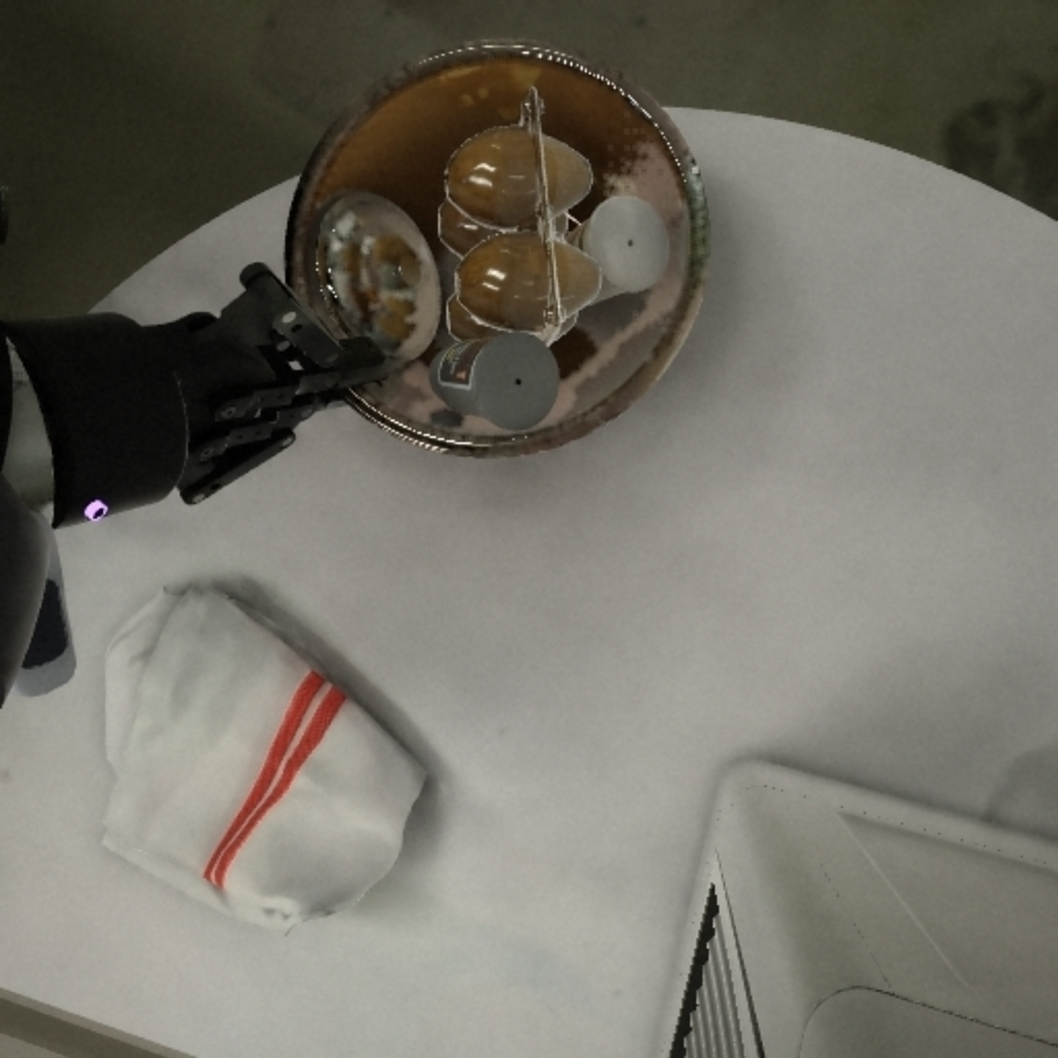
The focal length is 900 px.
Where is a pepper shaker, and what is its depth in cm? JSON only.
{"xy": [499, 370], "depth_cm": 40.5}
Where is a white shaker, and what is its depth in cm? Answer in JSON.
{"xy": [643, 238], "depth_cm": 42.5}
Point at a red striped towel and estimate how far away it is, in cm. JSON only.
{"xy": [298, 831], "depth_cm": 46.5}
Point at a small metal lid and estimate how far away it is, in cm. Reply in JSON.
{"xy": [379, 240], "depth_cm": 44.8}
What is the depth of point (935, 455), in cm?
47.5
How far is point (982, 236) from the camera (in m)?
0.477
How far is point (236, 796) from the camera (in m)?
0.493
